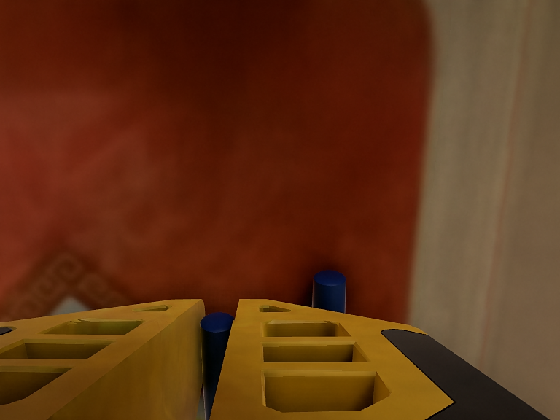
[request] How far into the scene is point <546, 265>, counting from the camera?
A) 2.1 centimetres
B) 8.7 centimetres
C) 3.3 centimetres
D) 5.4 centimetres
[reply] B
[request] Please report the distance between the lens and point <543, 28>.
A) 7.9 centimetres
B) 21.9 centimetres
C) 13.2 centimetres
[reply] A
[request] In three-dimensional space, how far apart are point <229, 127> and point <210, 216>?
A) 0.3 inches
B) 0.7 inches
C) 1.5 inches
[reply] B
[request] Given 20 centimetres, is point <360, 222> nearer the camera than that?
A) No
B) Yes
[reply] B
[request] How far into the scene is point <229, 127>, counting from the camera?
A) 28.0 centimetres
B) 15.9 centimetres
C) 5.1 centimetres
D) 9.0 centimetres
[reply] D
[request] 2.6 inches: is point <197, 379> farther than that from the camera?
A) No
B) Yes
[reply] B
